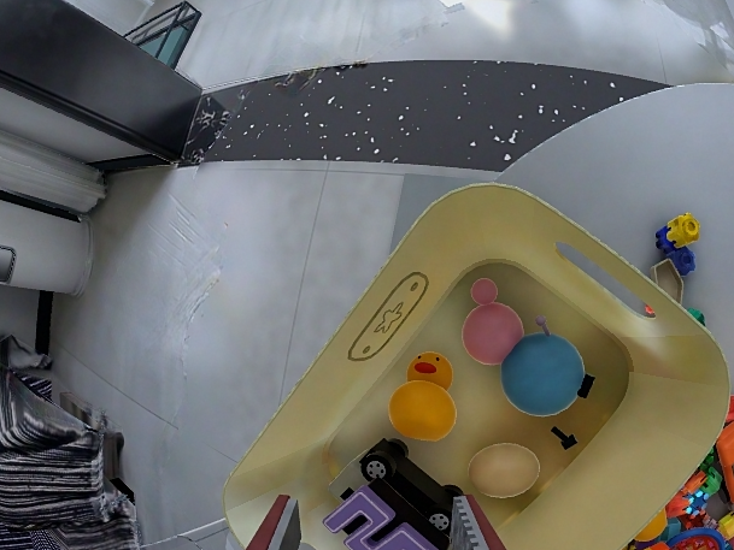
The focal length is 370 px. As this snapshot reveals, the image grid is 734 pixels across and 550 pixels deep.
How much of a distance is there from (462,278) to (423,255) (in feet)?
0.24

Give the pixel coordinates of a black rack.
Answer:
[183, 42]

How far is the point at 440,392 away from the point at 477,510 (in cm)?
10.4

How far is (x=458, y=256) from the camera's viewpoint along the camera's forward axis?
0.676ft

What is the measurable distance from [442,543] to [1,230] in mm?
1618

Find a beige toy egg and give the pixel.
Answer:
(511,468)

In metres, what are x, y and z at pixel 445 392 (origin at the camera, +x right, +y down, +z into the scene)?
(0.045, 0.069, 0.202)

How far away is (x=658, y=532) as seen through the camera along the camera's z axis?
133mm

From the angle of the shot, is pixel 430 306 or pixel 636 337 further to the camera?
pixel 430 306

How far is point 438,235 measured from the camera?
16.8 centimetres

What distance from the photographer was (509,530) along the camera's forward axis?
192 millimetres

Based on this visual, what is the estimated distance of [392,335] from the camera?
0.675 ft

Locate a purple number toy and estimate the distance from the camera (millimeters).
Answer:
(399,536), 165 millimeters

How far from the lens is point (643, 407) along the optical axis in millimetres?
157

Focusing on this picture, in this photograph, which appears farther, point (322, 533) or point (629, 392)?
point (322, 533)

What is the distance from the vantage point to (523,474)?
0.578 feet

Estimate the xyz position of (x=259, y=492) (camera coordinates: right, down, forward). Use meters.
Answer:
(-0.067, 0.136, 0.194)

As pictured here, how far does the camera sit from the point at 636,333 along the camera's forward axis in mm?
156

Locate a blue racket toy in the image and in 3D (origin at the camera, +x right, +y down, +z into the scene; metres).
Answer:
(677, 539), at (0.205, 0.179, 0.133)

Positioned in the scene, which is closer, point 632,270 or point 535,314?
point 632,270

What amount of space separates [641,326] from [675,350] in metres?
0.02
